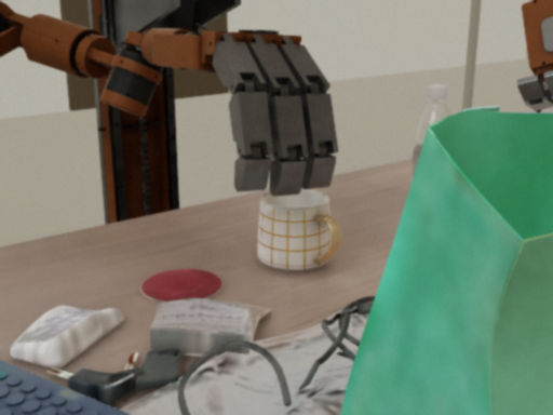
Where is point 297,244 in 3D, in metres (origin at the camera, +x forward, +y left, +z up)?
(0.814, -0.024, -0.043)

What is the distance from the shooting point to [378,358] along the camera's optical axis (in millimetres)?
380

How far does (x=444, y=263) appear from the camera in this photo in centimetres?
31.7

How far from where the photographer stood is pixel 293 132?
0.706m

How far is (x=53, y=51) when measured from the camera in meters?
1.042

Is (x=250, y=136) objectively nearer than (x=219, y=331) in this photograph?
No

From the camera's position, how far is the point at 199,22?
1248 millimetres

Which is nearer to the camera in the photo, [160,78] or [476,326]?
[476,326]

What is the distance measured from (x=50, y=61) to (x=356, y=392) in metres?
0.827

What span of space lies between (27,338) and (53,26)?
575mm

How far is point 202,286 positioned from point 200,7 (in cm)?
63.3

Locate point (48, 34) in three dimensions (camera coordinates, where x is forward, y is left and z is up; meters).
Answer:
(1.047, 0.338, 0.256)

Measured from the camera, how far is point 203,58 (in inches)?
29.36

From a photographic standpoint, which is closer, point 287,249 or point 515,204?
point 515,204

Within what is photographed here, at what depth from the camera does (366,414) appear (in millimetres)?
387

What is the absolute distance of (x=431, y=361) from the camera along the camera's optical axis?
0.327 metres

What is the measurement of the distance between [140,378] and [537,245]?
0.415m
